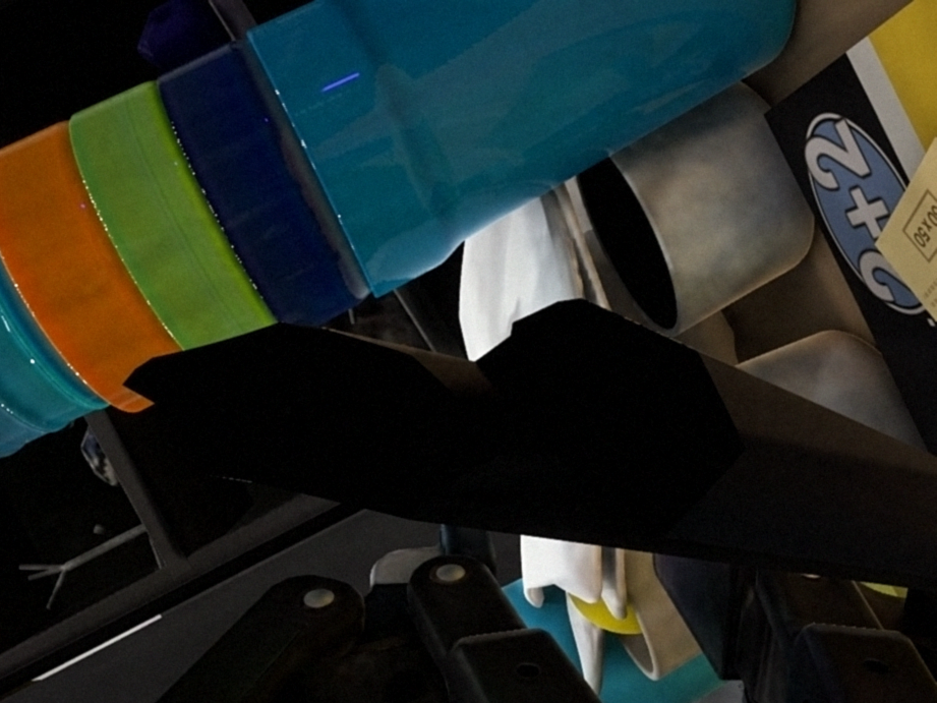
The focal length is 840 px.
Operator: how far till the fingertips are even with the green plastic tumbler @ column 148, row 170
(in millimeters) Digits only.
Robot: 78
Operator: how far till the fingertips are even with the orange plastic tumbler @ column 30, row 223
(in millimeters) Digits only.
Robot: 74
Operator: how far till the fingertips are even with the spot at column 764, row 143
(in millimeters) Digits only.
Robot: 135
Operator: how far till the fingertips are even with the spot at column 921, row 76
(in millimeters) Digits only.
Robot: 57
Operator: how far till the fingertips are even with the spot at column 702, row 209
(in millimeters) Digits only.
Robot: 126
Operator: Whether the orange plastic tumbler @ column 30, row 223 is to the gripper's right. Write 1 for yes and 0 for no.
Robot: 0
